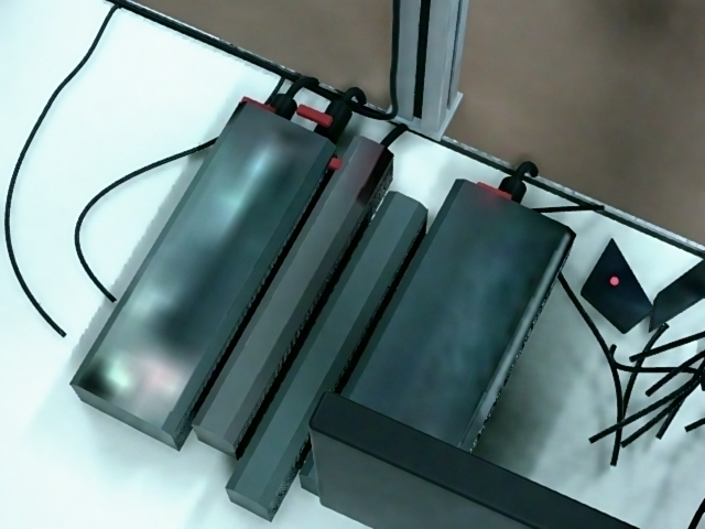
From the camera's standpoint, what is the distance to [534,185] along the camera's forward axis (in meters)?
1.210

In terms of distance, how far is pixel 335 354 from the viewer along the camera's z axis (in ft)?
3.585

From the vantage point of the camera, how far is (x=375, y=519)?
98.2 centimetres

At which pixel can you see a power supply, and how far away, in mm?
[332,335], 1098 mm

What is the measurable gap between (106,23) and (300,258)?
0.991 feet

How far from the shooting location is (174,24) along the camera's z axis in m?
1.256

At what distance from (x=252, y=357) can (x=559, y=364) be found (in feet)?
0.814

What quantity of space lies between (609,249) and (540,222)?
77 millimetres

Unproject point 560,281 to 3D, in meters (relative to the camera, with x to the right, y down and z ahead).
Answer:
(0.166, 0.014, 1.148)

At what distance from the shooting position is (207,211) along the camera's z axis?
1.136m

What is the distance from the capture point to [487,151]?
3.983ft

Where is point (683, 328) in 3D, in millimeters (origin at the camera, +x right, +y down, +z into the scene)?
(267, 52, 1159)

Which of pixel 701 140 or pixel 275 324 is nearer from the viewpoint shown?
pixel 275 324

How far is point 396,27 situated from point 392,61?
5.4cm

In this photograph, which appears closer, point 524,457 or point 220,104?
point 524,457

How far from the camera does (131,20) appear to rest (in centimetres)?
126.4

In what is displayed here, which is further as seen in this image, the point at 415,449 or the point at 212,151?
the point at 212,151

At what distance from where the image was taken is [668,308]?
1.151 metres
